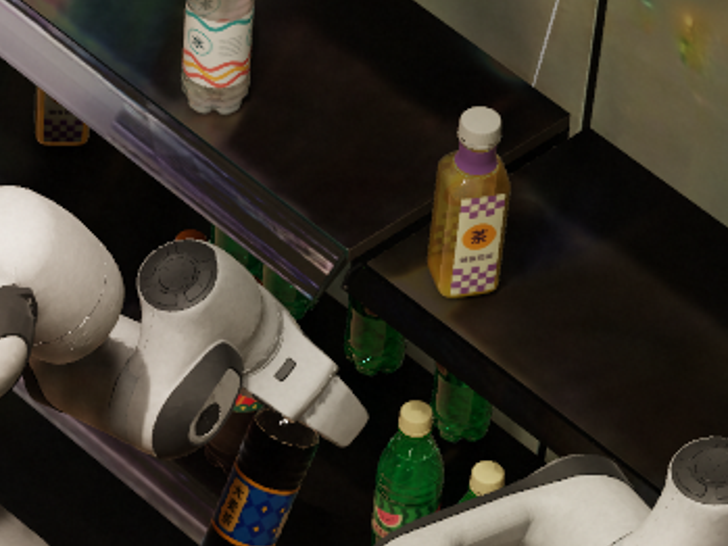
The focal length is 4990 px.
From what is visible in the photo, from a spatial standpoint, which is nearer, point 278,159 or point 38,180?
point 278,159

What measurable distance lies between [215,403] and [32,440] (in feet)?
4.160

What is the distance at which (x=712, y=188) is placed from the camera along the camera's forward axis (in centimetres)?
445.5

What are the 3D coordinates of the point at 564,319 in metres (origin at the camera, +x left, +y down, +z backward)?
(-0.175, 0.041, -4.361)

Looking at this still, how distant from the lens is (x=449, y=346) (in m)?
4.339

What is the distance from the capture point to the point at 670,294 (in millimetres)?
4393

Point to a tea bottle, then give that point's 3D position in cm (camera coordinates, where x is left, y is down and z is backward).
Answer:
[459, 209], at (-8.2, -5.5, -428.8)

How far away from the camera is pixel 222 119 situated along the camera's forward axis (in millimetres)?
4519

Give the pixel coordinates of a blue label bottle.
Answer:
[251,524]

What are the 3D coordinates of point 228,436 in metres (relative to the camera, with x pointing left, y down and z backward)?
(0.129, 0.156, -4.757)

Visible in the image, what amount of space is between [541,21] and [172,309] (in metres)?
0.568

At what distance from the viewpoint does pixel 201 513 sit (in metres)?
4.785

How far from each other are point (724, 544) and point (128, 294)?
1.351 m

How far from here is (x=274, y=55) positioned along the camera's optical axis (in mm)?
4588

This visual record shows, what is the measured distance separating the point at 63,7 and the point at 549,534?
1032 mm

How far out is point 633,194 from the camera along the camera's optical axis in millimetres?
4484

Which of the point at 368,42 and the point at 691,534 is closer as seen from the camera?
the point at 691,534

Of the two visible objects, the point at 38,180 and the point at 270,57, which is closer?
the point at 270,57

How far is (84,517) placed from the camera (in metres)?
5.344
